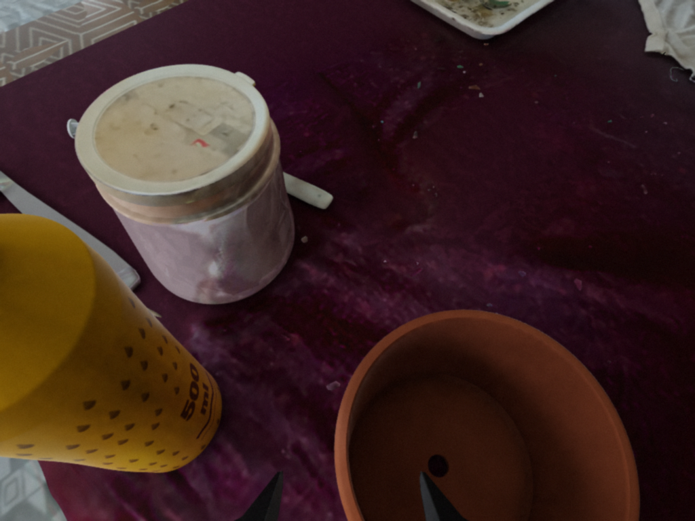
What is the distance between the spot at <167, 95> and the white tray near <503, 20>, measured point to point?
Approximately 0.384 m
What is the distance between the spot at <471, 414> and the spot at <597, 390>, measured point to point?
Approximately 0.096 m
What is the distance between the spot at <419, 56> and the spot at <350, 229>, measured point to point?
Approximately 0.221 m
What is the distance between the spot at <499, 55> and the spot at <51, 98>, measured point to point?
Approximately 0.433 m
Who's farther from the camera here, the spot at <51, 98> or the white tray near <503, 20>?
The white tray near <503, 20>
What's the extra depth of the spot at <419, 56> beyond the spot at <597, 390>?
Approximately 0.257 m
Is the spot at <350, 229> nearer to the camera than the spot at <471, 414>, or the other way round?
The spot at <471, 414>
